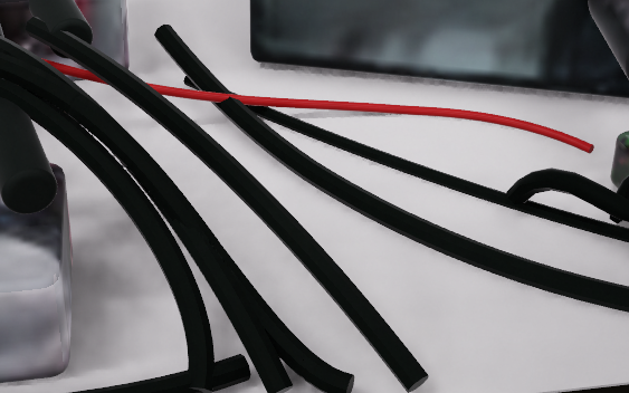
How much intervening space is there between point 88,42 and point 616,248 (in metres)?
0.135

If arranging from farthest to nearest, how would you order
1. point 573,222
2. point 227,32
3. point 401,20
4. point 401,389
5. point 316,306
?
point 227,32 > point 401,20 > point 573,222 > point 316,306 > point 401,389

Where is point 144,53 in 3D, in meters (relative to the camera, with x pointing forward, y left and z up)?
(0.381, 0.047, 0.039)

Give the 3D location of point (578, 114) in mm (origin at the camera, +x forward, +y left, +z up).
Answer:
(358, -68, 21)

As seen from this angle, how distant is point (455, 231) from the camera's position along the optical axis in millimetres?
315

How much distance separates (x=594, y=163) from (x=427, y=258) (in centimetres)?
5.9

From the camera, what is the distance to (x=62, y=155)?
1.110ft

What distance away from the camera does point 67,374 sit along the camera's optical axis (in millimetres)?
274

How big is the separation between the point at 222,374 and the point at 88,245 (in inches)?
2.28

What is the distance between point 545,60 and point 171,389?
14.8 cm

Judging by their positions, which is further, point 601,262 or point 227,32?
point 227,32

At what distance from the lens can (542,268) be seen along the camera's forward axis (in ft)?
0.971

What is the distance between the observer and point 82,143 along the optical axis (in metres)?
0.282

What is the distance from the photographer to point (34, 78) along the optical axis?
0.930 feet

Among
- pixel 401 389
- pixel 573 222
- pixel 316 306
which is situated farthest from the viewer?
pixel 573 222

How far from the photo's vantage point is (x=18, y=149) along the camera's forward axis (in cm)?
27.2

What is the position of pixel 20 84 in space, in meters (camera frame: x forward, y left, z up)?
(0.284, 0.060, 0.023)

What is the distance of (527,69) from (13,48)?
13.2 cm

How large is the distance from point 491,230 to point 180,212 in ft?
0.254

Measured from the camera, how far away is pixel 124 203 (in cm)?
27.9

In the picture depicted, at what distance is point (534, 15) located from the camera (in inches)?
13.87

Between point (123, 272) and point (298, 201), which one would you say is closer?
point (123, 272)

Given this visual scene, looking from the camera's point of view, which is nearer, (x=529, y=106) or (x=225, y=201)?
(x=225, y=201)
